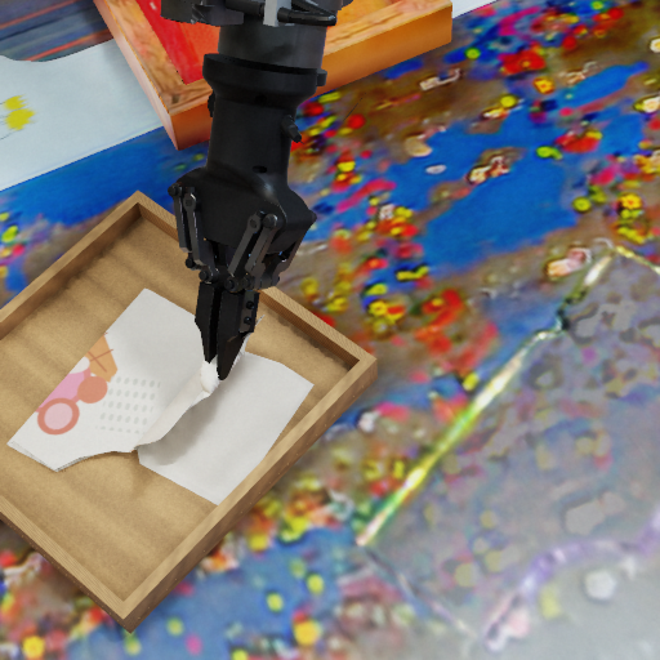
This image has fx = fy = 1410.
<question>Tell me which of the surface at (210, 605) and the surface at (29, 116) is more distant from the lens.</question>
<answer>The surface at (29, 116)</answer>
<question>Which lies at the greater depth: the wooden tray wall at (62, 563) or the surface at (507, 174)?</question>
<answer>The surface at (507, 174)</answer>
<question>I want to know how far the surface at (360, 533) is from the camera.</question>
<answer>90.8 centimetres</answer>
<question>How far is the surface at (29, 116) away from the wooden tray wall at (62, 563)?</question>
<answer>39.9 centimetres</answer>
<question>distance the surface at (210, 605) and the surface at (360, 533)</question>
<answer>10.6 centimetres</answer>
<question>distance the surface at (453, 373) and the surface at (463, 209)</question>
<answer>14.1 centimetres</answer>
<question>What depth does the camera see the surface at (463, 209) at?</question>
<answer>104.3 centimetres</answer>
